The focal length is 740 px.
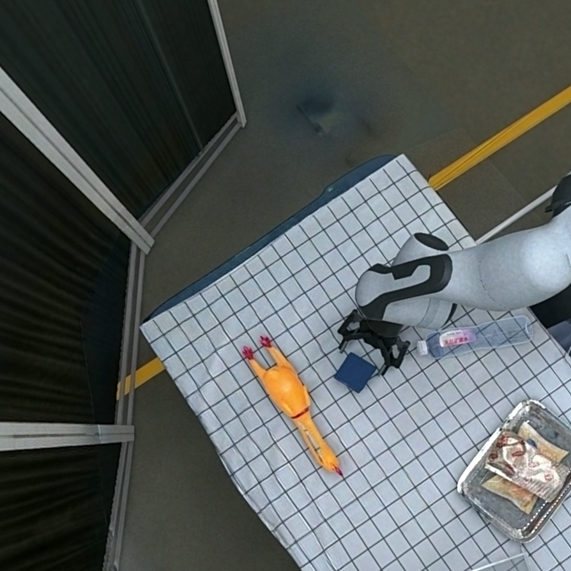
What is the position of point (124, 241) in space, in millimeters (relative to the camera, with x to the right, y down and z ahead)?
(-471, -127, 2164)

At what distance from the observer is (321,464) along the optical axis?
1.52m

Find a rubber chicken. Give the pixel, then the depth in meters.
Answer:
[289,402], 1.517 meters

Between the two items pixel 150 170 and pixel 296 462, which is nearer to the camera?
pixel 296 462

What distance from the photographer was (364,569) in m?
1.51

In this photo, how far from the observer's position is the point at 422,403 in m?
1.56

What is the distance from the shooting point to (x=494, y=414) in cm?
155.3

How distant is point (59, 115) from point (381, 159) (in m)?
0.70

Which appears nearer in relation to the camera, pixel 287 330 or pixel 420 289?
pixel 420 289

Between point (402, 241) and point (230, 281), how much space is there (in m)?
0.39

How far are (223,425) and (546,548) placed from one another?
2.333ft

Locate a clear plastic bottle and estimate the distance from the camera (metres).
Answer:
(464, 340), 1.527 metres

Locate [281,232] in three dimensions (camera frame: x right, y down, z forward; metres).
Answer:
(-0.009, -0.119, 1.654)

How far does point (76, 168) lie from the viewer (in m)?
1.69

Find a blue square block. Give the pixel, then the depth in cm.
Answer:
(351, 375), 153.3 cm

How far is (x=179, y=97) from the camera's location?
1949mm

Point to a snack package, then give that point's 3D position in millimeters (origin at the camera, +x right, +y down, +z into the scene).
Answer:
(543,481), at (517, 393, 1474)

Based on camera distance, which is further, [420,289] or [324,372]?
[324,372]

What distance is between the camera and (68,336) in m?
1.72

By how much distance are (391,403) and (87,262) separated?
2.723 feet

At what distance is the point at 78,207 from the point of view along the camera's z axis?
5.790ft
